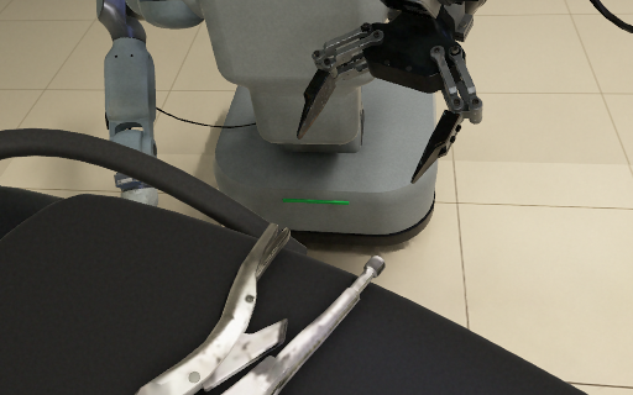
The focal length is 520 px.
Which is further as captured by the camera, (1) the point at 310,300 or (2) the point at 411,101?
(2) the point at 411,101

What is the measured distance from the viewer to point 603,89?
1739mm

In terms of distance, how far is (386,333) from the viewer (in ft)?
1.11

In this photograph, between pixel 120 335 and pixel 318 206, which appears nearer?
pixel 120 335

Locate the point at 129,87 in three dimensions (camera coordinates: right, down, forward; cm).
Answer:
(-40.2, -23.7, 111.4)

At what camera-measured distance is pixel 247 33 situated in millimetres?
850

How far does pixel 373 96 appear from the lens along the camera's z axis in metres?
1.39

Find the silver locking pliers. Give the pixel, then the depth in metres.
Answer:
[213,368], 0.304 metres

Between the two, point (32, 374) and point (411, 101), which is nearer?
point (32, 374)

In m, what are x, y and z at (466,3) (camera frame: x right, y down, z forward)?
(0.120, -0.155, 0.414)

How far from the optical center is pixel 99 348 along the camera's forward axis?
0.33 metres

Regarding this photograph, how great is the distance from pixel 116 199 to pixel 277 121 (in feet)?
2.01

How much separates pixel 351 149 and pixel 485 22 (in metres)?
1.15

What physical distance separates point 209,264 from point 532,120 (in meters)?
1.54

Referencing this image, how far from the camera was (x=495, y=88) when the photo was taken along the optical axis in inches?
70.30

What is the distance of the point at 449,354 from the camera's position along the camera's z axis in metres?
0.34

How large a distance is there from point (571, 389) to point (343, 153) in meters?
0.95

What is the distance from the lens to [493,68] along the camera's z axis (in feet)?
6.10
